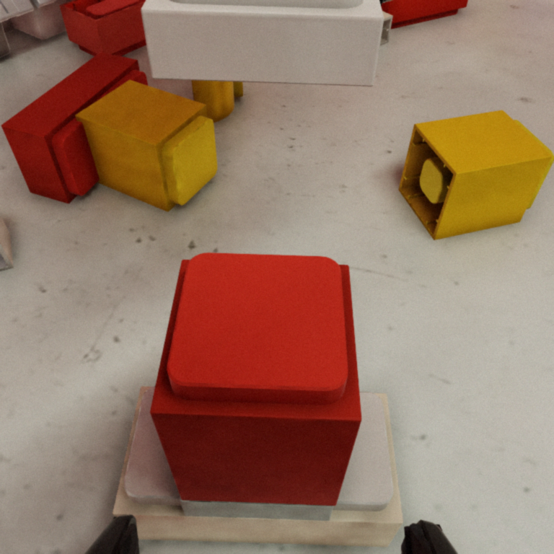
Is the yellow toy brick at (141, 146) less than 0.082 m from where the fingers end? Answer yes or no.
no

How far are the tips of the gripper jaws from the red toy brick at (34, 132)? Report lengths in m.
0.162 m

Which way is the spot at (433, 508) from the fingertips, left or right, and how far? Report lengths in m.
right 0.042 m

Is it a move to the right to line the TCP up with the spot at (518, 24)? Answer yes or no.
yes

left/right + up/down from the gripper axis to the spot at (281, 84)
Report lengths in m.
right 0.000 m; up 0.049 m

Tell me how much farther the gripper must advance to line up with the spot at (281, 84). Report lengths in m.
0.231 m

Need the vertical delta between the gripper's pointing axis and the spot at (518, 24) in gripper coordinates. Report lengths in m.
up 0.075 m

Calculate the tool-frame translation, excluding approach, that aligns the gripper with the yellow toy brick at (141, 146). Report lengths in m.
left 0.049 m; up 0.041 m

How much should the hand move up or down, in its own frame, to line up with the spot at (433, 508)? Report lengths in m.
down 0.028 m

